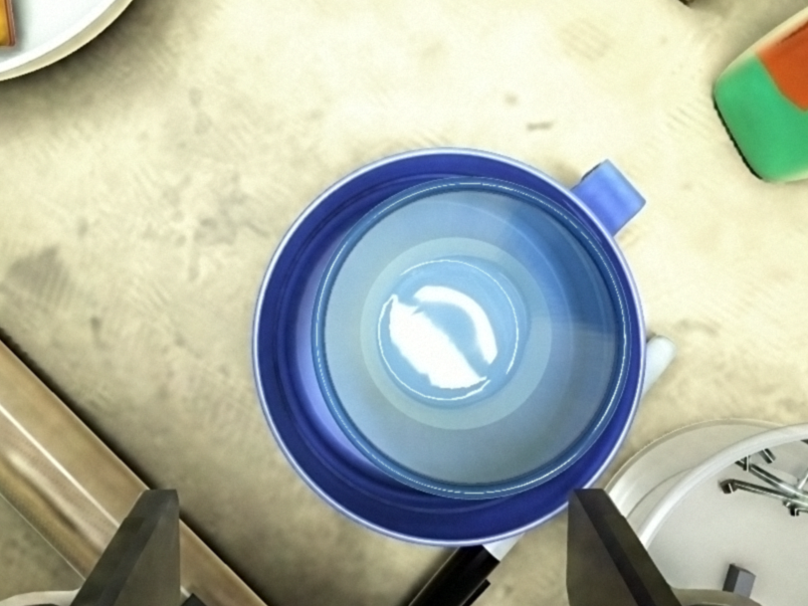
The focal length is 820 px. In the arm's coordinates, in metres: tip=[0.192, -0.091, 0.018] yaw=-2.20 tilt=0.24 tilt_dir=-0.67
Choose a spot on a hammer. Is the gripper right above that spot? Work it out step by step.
Hammer: pixel (7, 416)
Going straight down, the gripper lands at: (368, 433)
Error right in the picture ~ -0.107 m
Error up in the picture ~ 0.008 m
Picture right, in the arm's axes = (cos(yaw), sin(yaw)) = (cos(-2.20), sin(-2.20)) = (-0.589, -0.808)
Picture up, in the arm's axes = (-sin(yaw), cos(yaw)) = (0.808, -0.589)
Move = error right * picture right + error up * picture up = -0.107 * (-0.589, -0.808) + 0.008 * (0.808, -0.589) = (0.069, 0.082) m
Goal = tip + move = (0.192, -0.091) + (0.069, 0.082) = (0.261, -0.009) m
Distance to move = sqrt(0.069**2 + 0.082**2) = 0.107 m
Lined up (within 0.02 m)? 0.107 >= 0.02, so no
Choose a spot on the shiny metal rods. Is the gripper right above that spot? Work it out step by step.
Shiny metal rods: pixel (807, 498)
Going straight down, the gripper lands at: (368, 433)
Error right in the picture ~ 0.138 m
Error up in the picture ~ -0.020 m
Picture right, in the arm's axes = (cos(yaw), sin(yaw)) = (cos(-2.20), sin(-2.20)) = (-0.589, -0.808)
Picture up, in the arm's axes = (-sin(yaw), cos(yaw)) = (0.808, -0.589)
Move = error right * picture right + error up * picture up = 0.138 * (-0.589, -0.808) + (-0.020) * (0.808, -0.589) = (-0.097, -0.100) m
Goal = tip + move = (0.192, -0.091) + (-0.097, -0.100) = (0.095, -0.191) m
Distance to move = sqrt((-0.097)**2 + (-0.100)**2) = 0.139 m
Lined up (within 0.02 m)? 0.139 >= 0.02, so no
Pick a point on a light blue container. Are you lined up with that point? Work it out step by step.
Light blue container: pixel (431, 291)
Going straight down, the gripper lands at: (368, 433)
Error right in the picture ~ 0.020 m
Error up in the picture ~ 0.046 m
Picture right, in the arm's axes = (cos(yaw), sin(yaw)) = (cos(-2.20), sin(-2.20)) = (-0.589, -0.808)
Picture up, in the arm's axes = (-sin(yaw), cos(yaw)) = (0.808, -0.589)
Move = error right * picture right + error up * picture up = 0.020 * (-0.589, -0.808) + 0.046 * (0.808, -0.589) = (0.025, -0.043) m
Goal = tip + move = (0.192, -0.091) + (0.025, -0.043) = (0.217, -0.134) m
Distance to move = sqrt(0.025**2 + (-0.043)**2) = 0.050 m
Lined up (within 0.02 m)? 0.050 >= 0.02, so no
